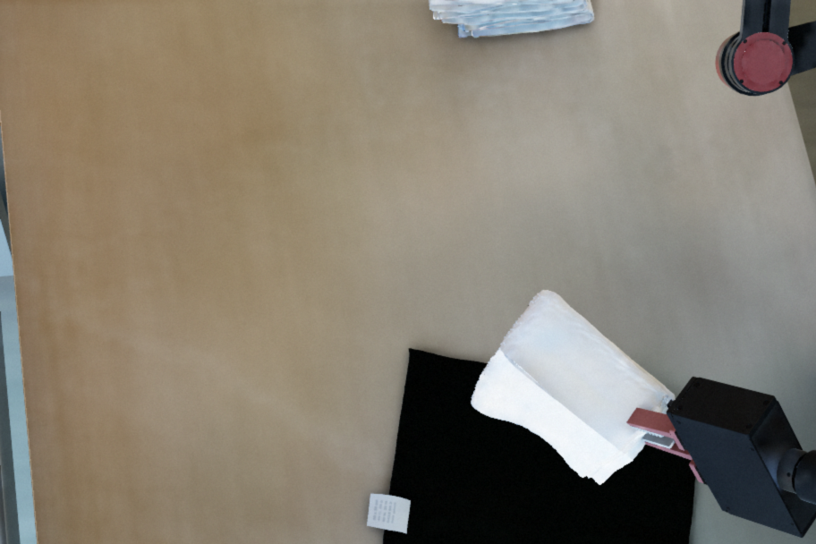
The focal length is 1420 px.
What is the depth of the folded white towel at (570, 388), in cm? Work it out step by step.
True span ~ 15.5 cm
Opposite edges: (501, 342), (642, 436)
Span in pixels = sqrt((642 - 501)**2 + (436 - 342)**2) = 169 px
Distance = focal length * true span / span in pixels = 1420 * 15.5 / 169 = 130.2 cm
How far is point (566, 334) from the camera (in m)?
1.314
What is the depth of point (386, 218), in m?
1.548
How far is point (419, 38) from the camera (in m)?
1.630
